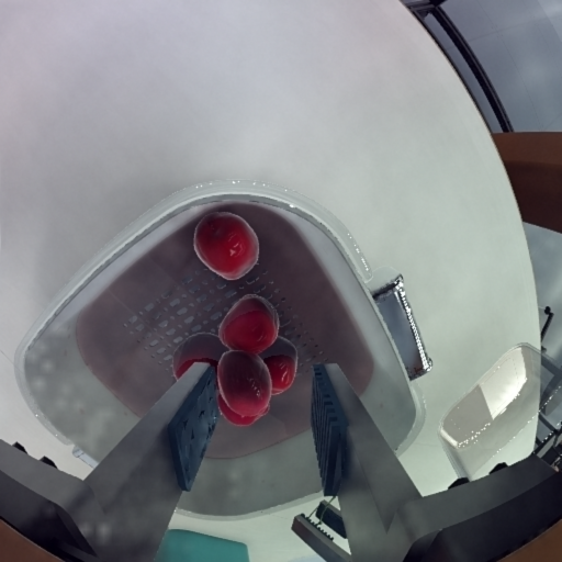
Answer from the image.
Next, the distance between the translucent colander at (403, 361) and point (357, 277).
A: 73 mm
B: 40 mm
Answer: B
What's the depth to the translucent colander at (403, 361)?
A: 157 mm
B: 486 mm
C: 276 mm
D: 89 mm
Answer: D
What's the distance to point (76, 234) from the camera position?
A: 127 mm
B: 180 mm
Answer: A
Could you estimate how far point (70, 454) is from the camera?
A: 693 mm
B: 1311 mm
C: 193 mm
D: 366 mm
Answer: C
